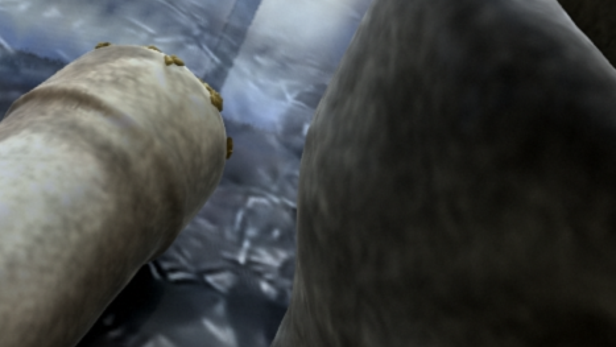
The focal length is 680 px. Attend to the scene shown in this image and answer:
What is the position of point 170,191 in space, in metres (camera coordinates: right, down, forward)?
(-0.025, 0.003, 0.122)

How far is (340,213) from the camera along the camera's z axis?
7.9 cm

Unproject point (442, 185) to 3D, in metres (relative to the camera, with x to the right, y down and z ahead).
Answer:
(0.013, 0.001, 0.066)

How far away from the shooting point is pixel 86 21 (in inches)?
8.33

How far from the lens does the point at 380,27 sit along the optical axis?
0.081m

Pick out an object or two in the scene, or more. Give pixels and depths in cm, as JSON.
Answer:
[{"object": "beige stone pestle", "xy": [15, 267], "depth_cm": 8.9}]

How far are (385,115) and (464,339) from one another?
0.083ft

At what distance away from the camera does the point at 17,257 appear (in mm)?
90

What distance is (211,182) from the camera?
13.8 centimetres

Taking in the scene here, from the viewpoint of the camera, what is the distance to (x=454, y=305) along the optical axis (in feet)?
0.215

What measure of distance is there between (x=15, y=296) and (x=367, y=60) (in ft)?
0.179

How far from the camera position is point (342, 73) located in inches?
3.63

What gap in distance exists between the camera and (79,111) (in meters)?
0.116
